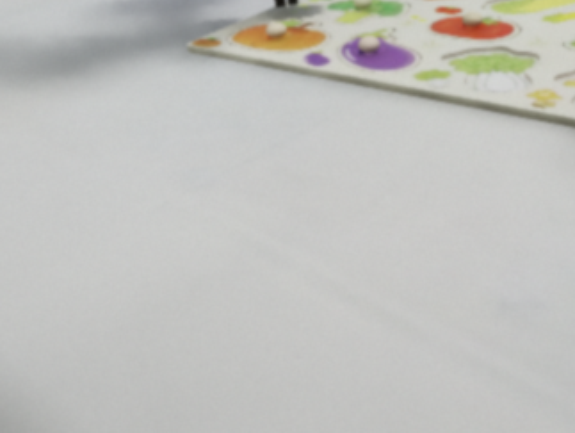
I'd like the distance from the camera to the point at (490,310). Use inches. 8.1 inches
Please determine whether the point at (184,70) is closer to the camera than the point at (45,310). (yes/no) no
Find the depth of the point at (451,154). Use inches. 11.5 inches
